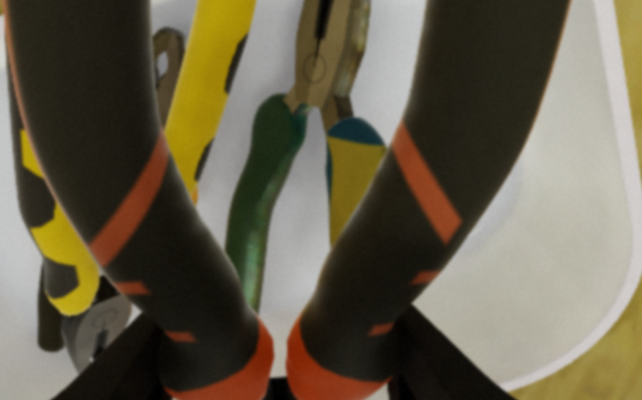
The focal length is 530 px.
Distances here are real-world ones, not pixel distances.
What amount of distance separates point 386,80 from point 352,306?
0.392 feet

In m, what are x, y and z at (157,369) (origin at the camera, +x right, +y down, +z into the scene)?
(-0.028, 0.029, 0.093)

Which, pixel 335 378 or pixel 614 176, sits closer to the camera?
pixel 335 378

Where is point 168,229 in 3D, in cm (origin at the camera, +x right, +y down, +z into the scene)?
(-2.0, 0.4, 6.8)

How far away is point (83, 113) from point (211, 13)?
89 mm

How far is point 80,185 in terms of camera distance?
2.32 inches

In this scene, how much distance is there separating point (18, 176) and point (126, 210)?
8.6 centimetres

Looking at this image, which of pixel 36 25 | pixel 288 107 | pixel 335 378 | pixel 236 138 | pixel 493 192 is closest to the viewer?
pixel 36 25

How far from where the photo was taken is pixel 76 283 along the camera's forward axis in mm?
167

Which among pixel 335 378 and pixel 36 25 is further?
pixel 335 378

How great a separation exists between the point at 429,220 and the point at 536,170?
139 mm

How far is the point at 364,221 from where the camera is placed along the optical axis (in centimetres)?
7.9

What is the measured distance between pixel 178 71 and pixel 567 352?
153 mm

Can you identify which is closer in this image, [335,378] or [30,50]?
[30,50]

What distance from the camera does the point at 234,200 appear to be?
0.624ft

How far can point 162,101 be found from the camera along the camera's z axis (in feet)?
0.564

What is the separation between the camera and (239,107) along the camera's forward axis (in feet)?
0.616

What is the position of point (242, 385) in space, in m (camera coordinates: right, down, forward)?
(-0.014, 0.032, 0.095)

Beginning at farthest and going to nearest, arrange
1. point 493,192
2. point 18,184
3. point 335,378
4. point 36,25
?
point 18,184, point 335,378, point 493,192, point 36,25

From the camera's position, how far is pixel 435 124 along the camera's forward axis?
0.064 m

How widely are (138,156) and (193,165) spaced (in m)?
0.106

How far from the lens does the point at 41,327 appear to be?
21.3cm

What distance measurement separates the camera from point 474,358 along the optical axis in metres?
0.193
